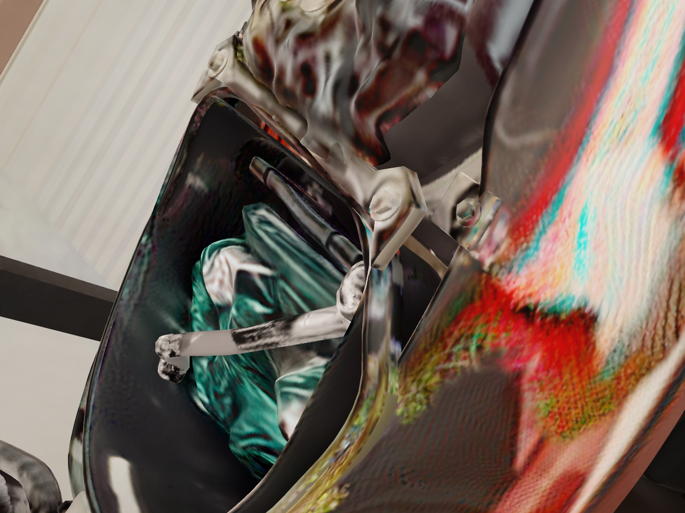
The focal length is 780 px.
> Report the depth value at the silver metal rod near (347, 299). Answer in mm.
310 millimetres
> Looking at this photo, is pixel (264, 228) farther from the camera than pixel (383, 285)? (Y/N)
Y
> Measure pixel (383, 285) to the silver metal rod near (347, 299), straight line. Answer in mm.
22 millimetres
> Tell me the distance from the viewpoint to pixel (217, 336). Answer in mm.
412 millimetres
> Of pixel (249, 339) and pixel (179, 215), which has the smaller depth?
pixel (249, 339)
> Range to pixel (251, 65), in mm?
405 millimetres
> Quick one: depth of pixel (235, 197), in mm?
494 millimetres
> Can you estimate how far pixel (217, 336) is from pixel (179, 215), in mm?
104 millimetres
